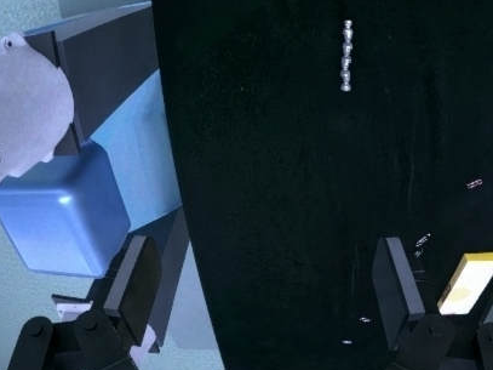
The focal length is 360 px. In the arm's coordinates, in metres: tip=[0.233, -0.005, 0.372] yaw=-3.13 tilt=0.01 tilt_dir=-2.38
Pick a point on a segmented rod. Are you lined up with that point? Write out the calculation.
Segmented rod: pixel (347, 57)
Going straight down, the gripper lands at: (272, 59)
Offset right in the picture ≈ 0.081 m
Offset up in the picture ≈ 0.005 m
Picture right, in the arm's axes = (cos(yaw), sin(yaw)) = (cos(-3.13), sin(-3.13)) = (-1.000, -0.012)
Picture up, in the arm's axes = (-sin(yaw), cos(yaw)) = (0.012, -1.000)
Move = offset right · picture right + offset up · picture up = 0.081 · (-1.000, -0.012) + 0.005 · (0.012, -1.000) = (-0.081, -0.006) m
Goal = tip + move = (0.233, -0.005) + (-0.081, -0.006) = (0.152, -0.011) m
Distance to move = √((-0.081)² + (-0.006)²) = 0.081 m
Lined up (within 0.02 m)? 0.081 ≥ 0.02, so no
